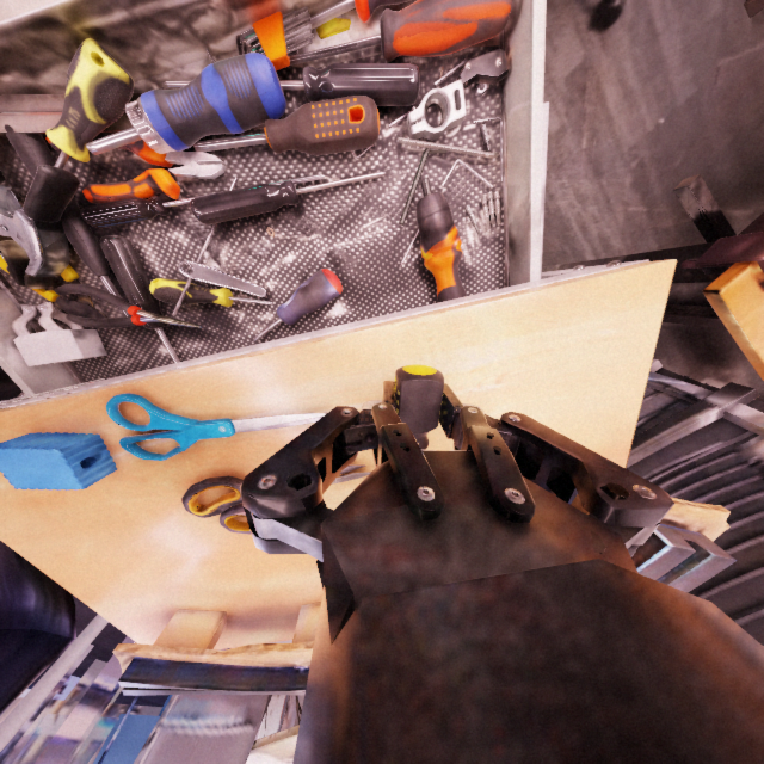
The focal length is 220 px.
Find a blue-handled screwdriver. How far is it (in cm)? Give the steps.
Pixel: (159, 121)
Edges: (89, 151), (277, 78)
Size in the image = √((277 − 89)² + (151 − 78)²) = 202 px
Actual size ≈ 18.3 cm
Distance from the camera = focal length × actual size ÷ size in the image = 220 × 18.3 ÷ 202 = 19.9 cm
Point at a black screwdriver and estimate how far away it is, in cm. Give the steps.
Pixel: (270, 202)
Edges: (192, 213), (385, 172)
Size in the image = √((385 − 192)² + (213 − 172)²) = 197 px
Actual size ≈ 19.6 cm
Distance from the camera = focal length × actual size ÷ size in the image = 220 × 19.6 ÷ 197 = 21.9 cm
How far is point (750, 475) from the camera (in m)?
0.365
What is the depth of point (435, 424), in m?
0.144
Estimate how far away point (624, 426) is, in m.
0.215
